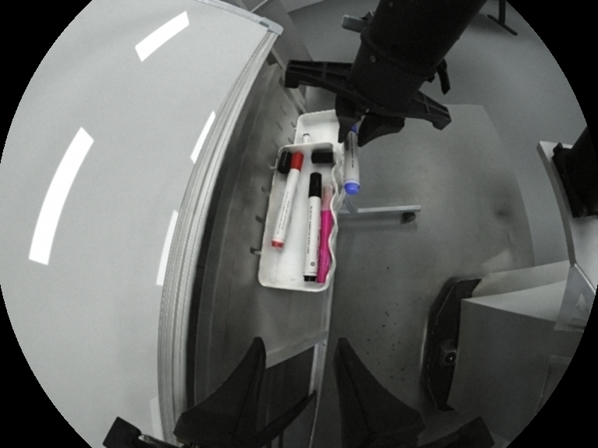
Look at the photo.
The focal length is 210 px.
Q1. Measure how far the white marker at (314,229) and point (274,235) are from each other. Round it. Don't use digits.
A1. five centimetres

Q2. If you stretched a string from point (321,305) straight to point (399,29), how long would it be? Round it. Don't use digits.
A2. forty-seven centimetres

Q3. Less than 10 centimetres from the camera: is that where the white marker at (314,229) is?
A3. no

Q4. Which is more close to camera, point (367,65) or point (321,305)?
A4. point (367,65)

Q5. Find the distance between point (327,107) and the camera. Round it. Don't use digits.
A5. one hundred twenty-five centimetres

Q6. Point (367,65) from point (177,244), distance? Round it. Don't use digits.
A6. seventeen centimetres

Q7. Give me the depth of point (177,244). Round it. Don't use digits.
A7. eleven centimetres

Q8. Give the 3D distance separating point (367,93) and point (327,107). Round it. Don't use digits.
A8. one hundred thirty-one centimetres

